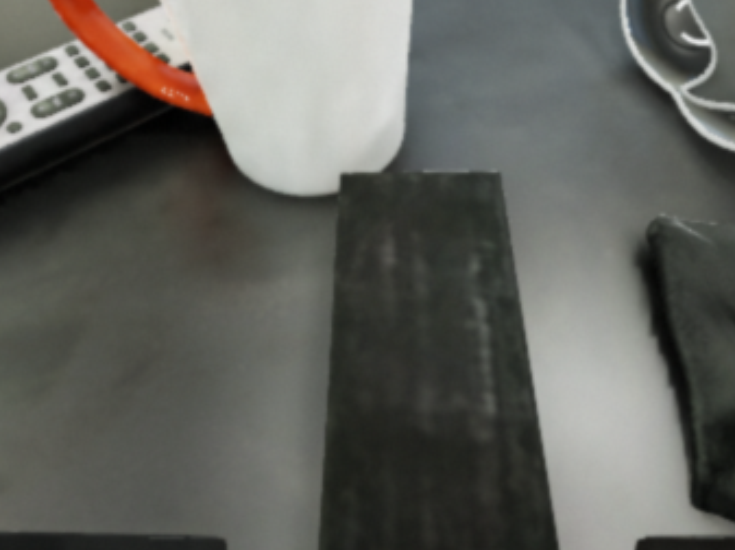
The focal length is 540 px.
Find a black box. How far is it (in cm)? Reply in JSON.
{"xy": [419, 372], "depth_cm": 14.0}
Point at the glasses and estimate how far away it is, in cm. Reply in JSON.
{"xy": [666, 27], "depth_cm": 25.7}
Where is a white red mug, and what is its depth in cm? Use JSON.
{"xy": [284, 31], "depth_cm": 14.8}
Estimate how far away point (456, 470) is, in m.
0.127
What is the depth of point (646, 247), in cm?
19.6
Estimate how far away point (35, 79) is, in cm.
22.0
